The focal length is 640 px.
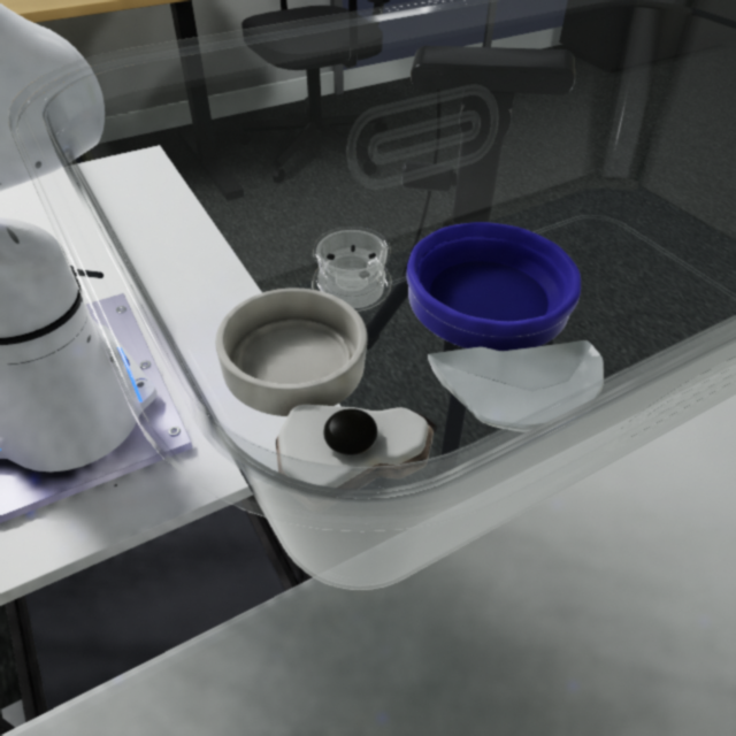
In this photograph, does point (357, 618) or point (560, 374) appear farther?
point (357, 618)

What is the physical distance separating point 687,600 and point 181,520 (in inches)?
18.59

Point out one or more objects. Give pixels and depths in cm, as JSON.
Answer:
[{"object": "clear cap", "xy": [363, 284], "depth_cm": 14.7}, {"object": "off-white round container", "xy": [270, 358], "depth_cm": 13.8}, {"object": "purple bottle cap", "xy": [524, 301], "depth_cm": 15.3}]

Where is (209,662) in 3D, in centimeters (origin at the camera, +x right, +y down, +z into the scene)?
(-9.5, 17.7, 38.6)

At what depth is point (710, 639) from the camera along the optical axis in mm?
399

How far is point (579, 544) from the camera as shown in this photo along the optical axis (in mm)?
444

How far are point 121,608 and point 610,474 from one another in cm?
95.2

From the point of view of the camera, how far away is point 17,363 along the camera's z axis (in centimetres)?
58.0

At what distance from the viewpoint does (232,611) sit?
112.7cm

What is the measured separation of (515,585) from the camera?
42.2 cm

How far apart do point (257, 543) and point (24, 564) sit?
2.050ft

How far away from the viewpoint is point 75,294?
59.7 cm

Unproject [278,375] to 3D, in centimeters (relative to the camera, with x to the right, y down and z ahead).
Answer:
(-1.9, 0.2, 13.5)

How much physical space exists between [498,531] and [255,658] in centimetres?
18.1

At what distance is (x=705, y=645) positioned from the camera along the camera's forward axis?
39.6 centimetres

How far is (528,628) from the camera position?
403mm

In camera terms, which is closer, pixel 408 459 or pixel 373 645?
pixel 408 459

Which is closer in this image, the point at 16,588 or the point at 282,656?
the point at 282,656
